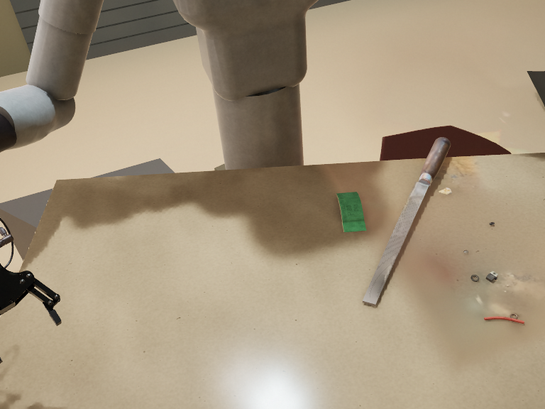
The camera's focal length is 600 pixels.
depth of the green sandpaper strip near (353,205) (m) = 1.025
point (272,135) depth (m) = 1.156
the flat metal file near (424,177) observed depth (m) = 1.036
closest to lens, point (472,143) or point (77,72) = point (77,72)
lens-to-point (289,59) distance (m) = 1.068
